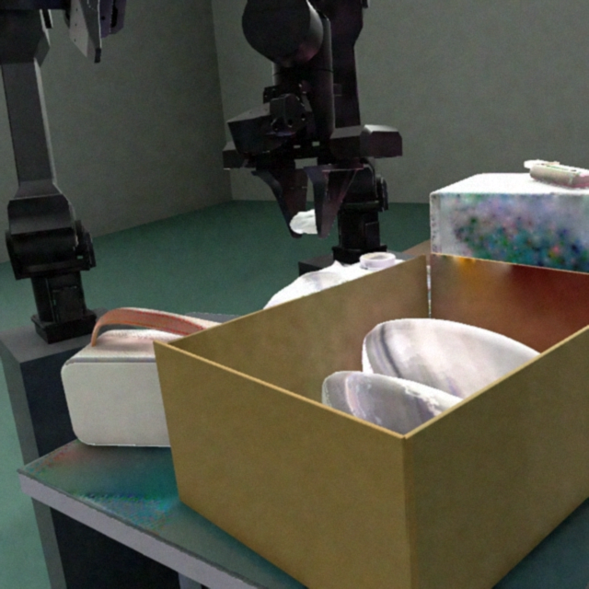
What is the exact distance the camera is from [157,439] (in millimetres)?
521

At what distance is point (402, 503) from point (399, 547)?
2.4cm

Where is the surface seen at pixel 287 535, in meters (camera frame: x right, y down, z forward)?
(-0.004, 0.129, 0.362)

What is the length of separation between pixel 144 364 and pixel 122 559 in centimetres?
46.7

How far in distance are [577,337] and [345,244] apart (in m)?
0.681

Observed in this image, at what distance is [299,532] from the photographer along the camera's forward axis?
1.155 feet

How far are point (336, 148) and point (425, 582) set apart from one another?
1.271 feet

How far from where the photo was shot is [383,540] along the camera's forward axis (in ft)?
0.992

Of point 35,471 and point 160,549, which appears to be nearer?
point 160,549

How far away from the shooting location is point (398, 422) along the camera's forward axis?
0.448m

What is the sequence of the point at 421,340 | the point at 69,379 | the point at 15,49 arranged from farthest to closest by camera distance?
the point at 15,49 → the point at 69,379 → the point at 421,340

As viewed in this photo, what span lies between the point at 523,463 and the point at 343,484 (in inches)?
4.08

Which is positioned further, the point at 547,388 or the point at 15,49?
the point at 15,49

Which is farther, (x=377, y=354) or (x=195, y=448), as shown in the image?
(x=377, y=354)

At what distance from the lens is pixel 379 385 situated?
0.464 metres

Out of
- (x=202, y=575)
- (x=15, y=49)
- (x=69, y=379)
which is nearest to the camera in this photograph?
(x=202, y=575)

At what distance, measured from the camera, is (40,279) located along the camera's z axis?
784 mm

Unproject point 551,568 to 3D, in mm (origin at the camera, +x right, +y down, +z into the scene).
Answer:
(137, 146, 361)

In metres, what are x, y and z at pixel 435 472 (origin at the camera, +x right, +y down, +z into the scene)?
(0.062, 0.078, 0.297)

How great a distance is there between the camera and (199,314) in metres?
1.301

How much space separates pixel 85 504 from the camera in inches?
18.13

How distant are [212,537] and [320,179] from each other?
0.341 m

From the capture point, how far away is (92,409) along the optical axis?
0.522 metres
